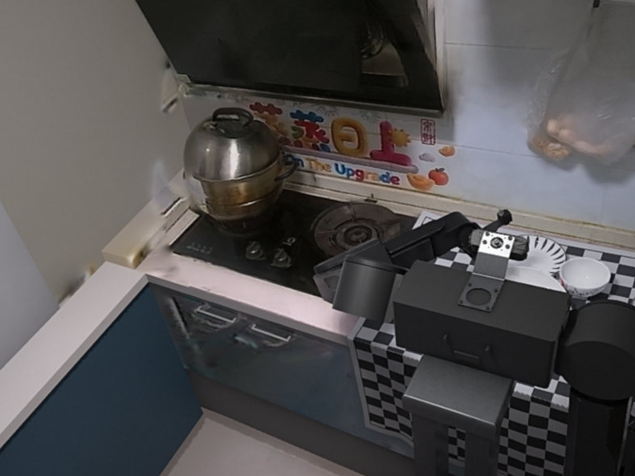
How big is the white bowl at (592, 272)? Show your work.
True size ≈ 11.8 cm
Opposite edges: (559, 277), (609, 277)
Size in pixels = 609 − 559 = 50 px
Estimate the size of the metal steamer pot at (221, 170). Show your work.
True size ≈ 35.4 cm
Opposite edges: (199, 121), (268, 212)
Size in pixels = √((268 − 199)² + (212 − 121)²) = 114 px
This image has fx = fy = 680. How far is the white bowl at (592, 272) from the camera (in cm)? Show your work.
Depth = focal length × true size ÷ size in pixels = 680 × 11.8 ÷ 50 = 160.5 cm
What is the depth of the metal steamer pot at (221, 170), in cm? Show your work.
Depth = focal length × true size ÷ size in pixels = 680 × 35.4 ÷ 114 = 211.2 cm
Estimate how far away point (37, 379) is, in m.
1.93
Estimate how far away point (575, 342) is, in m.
1.02
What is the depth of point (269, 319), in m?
1.95
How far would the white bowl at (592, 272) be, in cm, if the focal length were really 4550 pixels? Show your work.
Depth = focal length × true size ÷ size in pixels = 4550 × 11.8 ÷ 50 = 1073.8 cm
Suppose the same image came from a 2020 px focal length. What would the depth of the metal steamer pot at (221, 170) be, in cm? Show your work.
Depth = focal length × true size ÷ size in pixels = 2020 × 35.4 ÷ 114 = 627.3 cm
